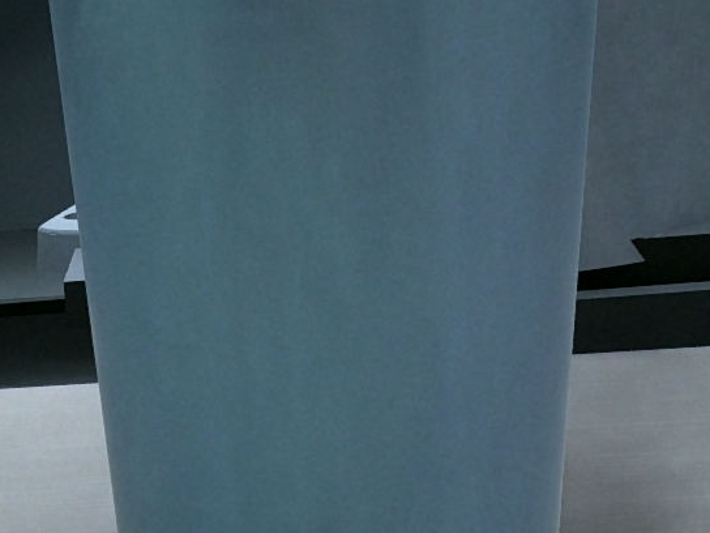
So how far away from us is the pale blue mug @ (380, 413) in this picture? Answer: I'd estimate 500 mm.
Say which is more distant from the camera: the point at (633, 234) or the point at (205, 320). Answer: Probably the point at (633, 234).
Let me know the depth of the point at (492, 525). Answer: It's 511 mm away.
how far away is the pale blue mug @ (380, 413) from the point at (631, 361) Answer: It's about 218 mm.
